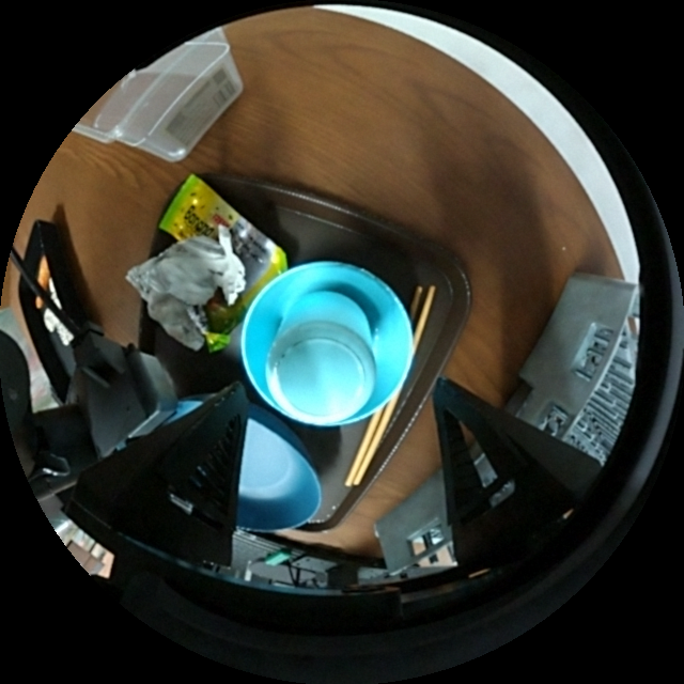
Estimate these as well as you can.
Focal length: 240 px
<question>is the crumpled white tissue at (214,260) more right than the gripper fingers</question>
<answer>no</answer>
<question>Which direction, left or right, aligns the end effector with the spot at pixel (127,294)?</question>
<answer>left</answer>
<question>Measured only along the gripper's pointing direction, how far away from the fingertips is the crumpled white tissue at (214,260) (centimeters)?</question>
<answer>8.5 cm</answer>
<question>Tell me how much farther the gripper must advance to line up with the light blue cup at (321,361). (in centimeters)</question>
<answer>2.1 cm</answer>
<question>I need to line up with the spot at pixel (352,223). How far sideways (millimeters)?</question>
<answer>right 13 mm</answer>
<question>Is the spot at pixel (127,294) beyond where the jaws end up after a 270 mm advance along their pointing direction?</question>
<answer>no</answer>
